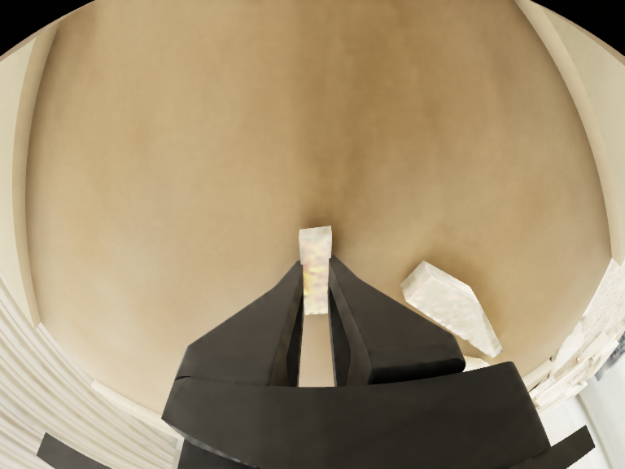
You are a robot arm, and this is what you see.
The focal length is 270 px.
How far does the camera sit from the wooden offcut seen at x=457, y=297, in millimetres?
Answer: 125 millimetres.
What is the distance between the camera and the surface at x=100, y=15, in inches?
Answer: 2.5 inches.
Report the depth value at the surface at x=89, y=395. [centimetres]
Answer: 90.0 centimetres.
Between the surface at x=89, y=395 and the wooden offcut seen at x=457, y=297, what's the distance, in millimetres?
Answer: 1674 millimetres.
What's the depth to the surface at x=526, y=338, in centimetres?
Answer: 17.5 centimetres.
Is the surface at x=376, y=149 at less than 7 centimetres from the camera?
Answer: No.
